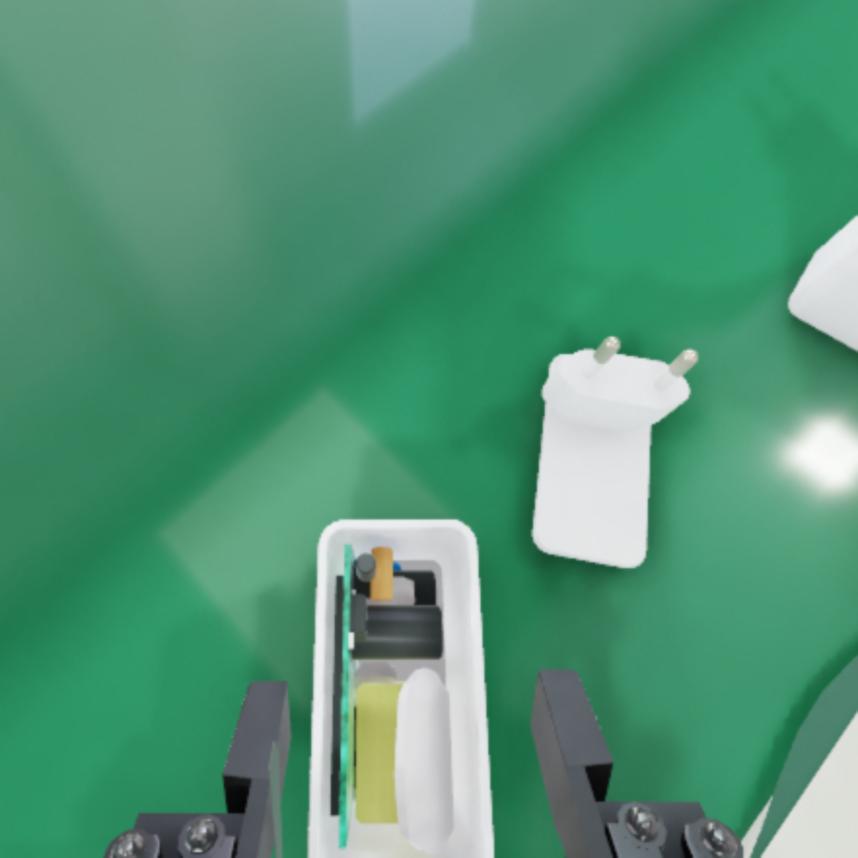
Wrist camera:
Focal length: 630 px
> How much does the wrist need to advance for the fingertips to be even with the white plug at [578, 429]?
~7.5cm
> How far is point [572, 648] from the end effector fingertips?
~6.4cm
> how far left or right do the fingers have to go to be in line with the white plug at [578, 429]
Right by 5.0cm
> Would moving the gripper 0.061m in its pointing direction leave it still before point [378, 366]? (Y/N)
Y
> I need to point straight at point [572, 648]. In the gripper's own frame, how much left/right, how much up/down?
Right by 4.4cm / down by 2.4cm
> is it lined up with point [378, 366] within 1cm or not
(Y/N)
N
